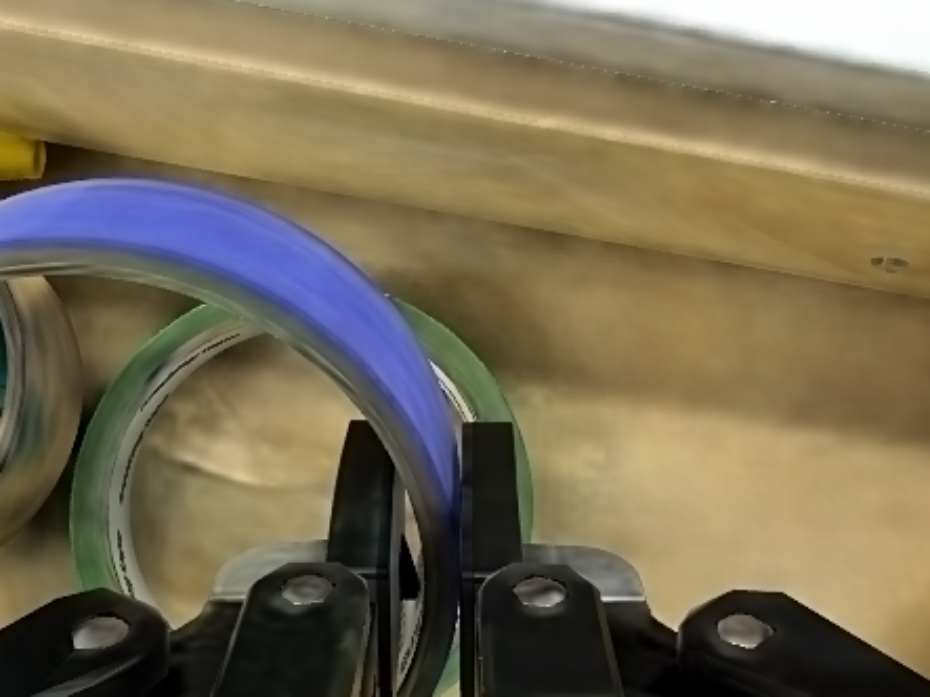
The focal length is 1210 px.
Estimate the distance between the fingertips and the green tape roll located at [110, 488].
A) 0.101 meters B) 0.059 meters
A
